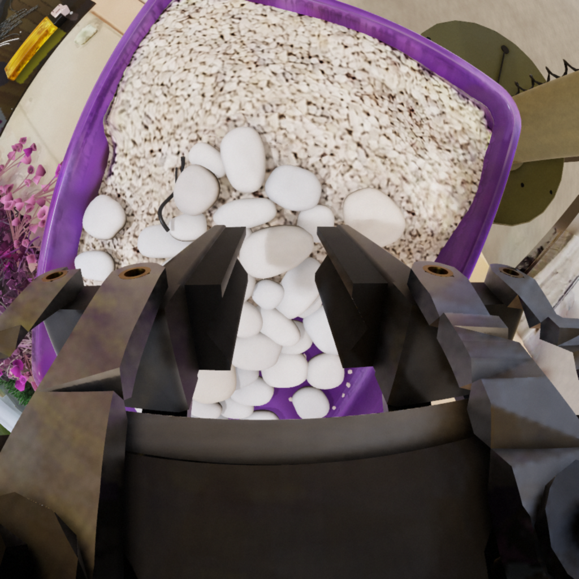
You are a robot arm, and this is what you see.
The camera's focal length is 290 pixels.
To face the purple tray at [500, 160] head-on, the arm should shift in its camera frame up.
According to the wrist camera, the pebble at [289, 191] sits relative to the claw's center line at 2.0 centimeters up.
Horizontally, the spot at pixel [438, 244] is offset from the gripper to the right.
